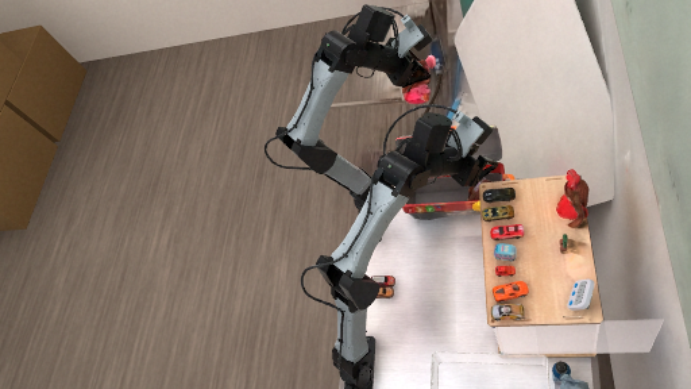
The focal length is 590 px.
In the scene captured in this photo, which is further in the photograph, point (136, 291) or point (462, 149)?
point (136, 291)

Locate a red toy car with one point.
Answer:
(509, 230)

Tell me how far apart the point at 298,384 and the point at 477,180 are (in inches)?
52.55

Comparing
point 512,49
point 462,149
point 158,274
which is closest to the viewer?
point 462,149

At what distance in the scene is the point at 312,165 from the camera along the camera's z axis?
4.328 ft

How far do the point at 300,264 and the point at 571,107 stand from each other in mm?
1228

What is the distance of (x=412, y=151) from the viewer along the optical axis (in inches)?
44.07

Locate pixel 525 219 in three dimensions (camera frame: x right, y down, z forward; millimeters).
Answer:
(383, 53, 1256)

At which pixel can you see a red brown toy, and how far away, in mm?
[578,201], 1159 mm

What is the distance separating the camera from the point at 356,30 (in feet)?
4.06

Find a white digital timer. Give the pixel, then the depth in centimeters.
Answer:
[582,295], 110.1 centimeters

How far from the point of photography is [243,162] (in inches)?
111.81

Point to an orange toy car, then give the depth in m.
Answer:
[517,292], 1.169 m

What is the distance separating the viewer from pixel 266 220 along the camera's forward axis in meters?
2.63

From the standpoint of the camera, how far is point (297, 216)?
259.0 centimetres

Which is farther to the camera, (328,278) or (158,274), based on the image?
(158,274)

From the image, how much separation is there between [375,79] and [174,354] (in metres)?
1.54

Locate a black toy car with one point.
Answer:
(508, 193)

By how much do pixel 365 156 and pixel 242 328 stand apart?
0.91 m

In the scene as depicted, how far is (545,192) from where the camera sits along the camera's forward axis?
127.2 centimetres

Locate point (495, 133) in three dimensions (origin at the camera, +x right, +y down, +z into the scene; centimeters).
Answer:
(37.7, -15.4, 147.9)

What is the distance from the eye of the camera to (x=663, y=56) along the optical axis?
110.2 cm
